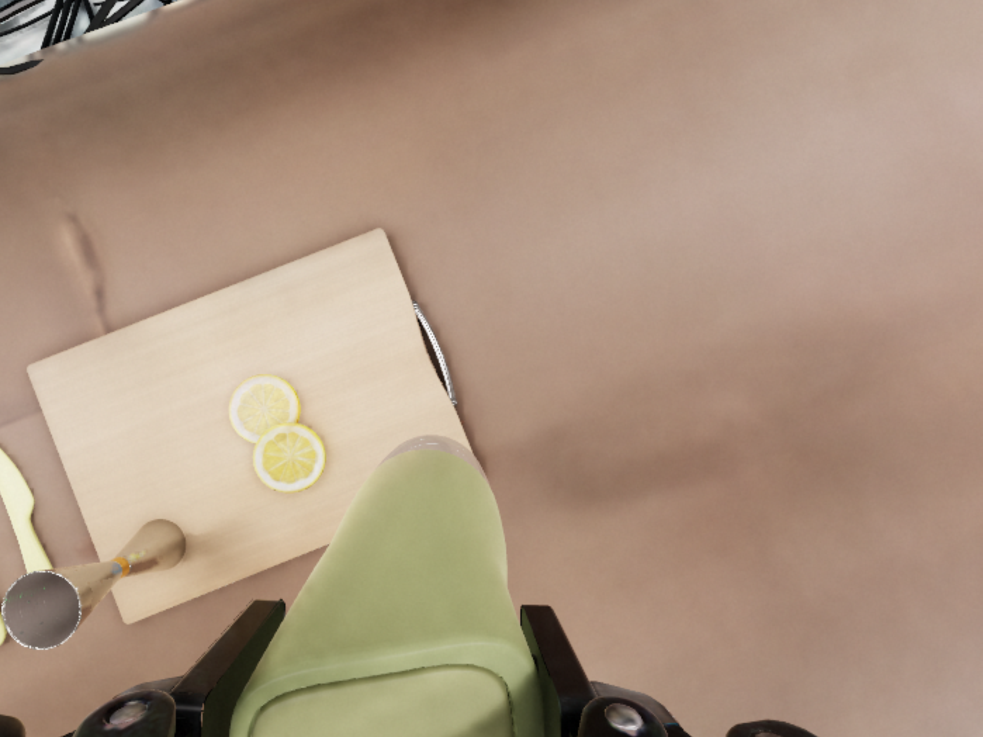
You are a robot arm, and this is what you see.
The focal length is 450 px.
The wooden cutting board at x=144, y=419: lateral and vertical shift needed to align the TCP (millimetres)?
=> left by 249 mm, then up by 41 mm
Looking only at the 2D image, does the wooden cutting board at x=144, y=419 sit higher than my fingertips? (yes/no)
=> yes
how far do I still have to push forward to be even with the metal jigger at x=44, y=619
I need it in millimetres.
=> approx. 176 mm
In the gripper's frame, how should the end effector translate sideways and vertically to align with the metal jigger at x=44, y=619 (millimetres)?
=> left by 245 mm, then down by 81 mm
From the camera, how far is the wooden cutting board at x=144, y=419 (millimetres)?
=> approx. 388 mm
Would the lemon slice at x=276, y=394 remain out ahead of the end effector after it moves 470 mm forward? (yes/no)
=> no
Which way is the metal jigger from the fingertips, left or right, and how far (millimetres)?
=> left by 245 mm
